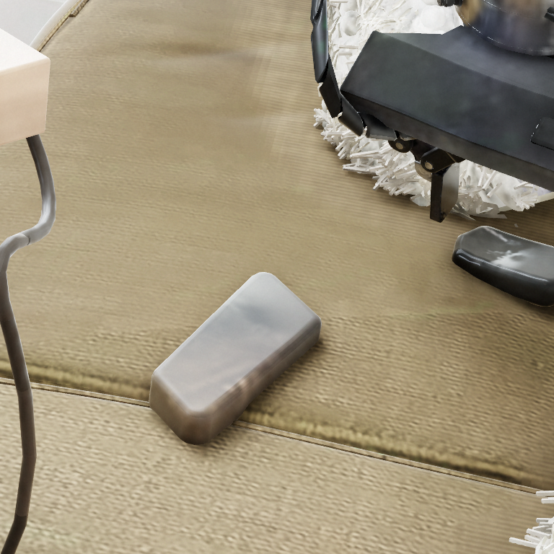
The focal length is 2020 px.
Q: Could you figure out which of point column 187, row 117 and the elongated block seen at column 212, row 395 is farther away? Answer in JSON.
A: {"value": "point column 187, row 117"}
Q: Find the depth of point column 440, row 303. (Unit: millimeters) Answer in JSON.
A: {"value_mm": 1083}
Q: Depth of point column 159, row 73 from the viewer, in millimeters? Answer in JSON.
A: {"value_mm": 1265}
